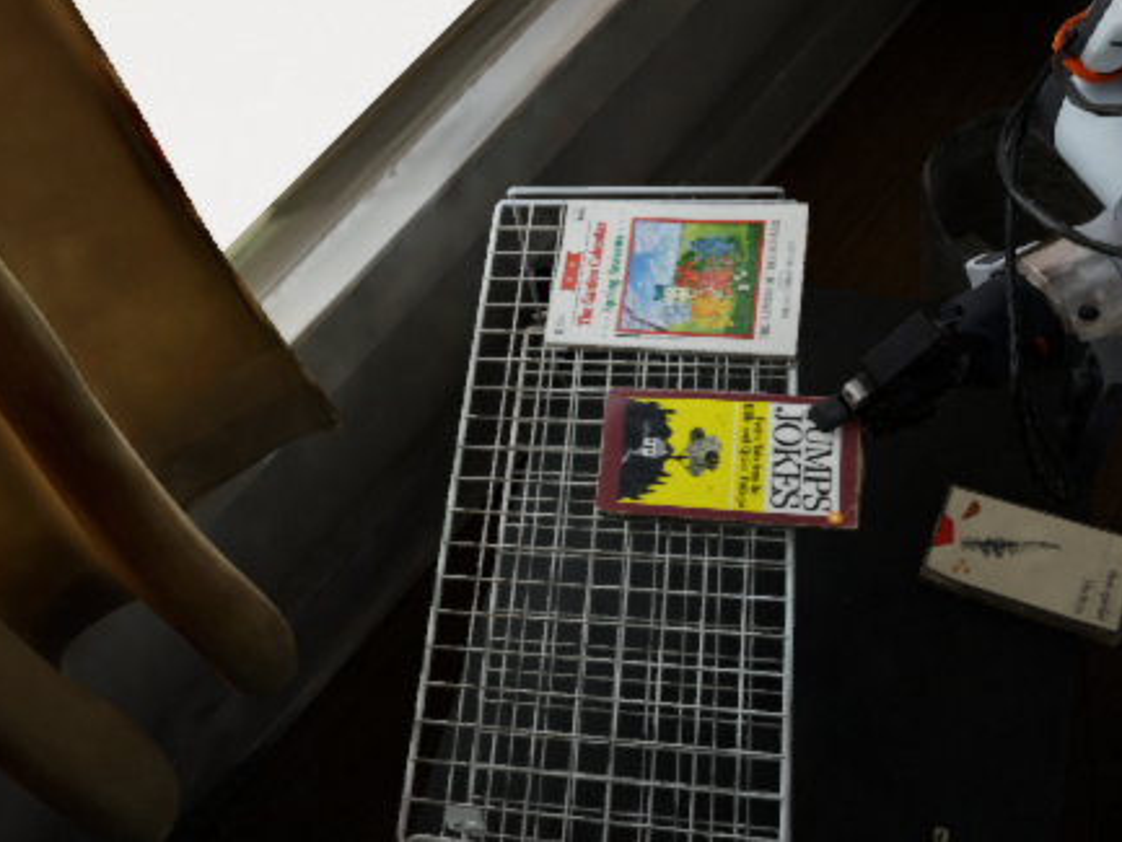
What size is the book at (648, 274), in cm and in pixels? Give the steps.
Real size ≈ 19.2 cm
Endpoints: (557, 269), (802, 284)
Apparent size = sqrt((802 - 557)^2 + (284 - 269)^2) = 245 px
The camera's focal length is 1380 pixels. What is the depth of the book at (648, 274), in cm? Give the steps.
Depth = focal length * real size / apparent size = 1380 * 19.2 / 245 = 108.1 cm
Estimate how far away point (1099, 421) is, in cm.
94.4
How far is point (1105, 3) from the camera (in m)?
0.842
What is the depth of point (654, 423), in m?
1.017
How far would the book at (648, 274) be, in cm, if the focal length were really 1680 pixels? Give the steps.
Depth = focal length * real size / apparent size = 1680 * 19.2 / 245 = 131.7 cm
